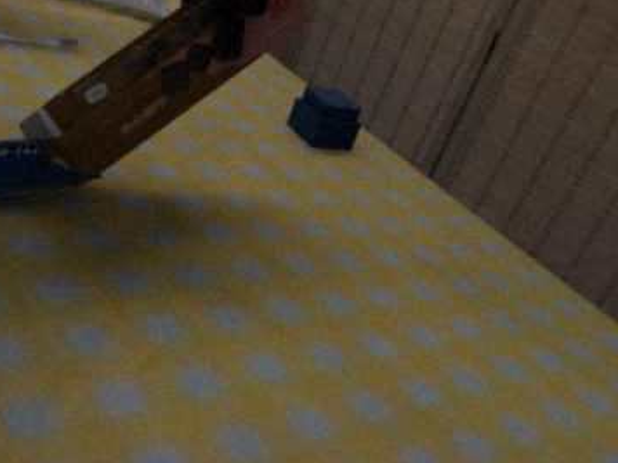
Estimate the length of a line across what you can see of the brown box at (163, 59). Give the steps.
Actual size ≈ 7.0 cm
Edge pixels: (144, 33), (195, 103)
Size in the image = √((195 - 144)² + (103 - 33)²) = 87 px
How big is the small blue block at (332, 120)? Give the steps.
Actual size ≈ 8.8 cm
Edge pixels: (293, 107), (359, 130)
Size in the image = √((359 - 293)² + (130 - 107)²) = 70 px
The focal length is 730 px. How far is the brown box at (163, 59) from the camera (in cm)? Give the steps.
Depth = focal length × actual size / size in the image = 730 × 7.0 / 87 = 58.7 cm
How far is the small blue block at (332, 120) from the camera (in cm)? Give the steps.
Depth = focal length × actual size / size in the image = 730 × 8.8 / 70 = 91.8 cm
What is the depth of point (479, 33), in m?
1.250
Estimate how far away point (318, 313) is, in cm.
60.1
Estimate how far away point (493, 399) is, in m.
0.581
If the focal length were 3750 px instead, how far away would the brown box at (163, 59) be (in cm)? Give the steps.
Depth = focal length × actual size / size in the image = 3750 × 7.0 / 87 = 301.7 cm
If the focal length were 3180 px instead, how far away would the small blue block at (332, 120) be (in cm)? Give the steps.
Depth = focal length × actual size / size in the image = 3180 × 8.8 / 70 = 399.8 cm
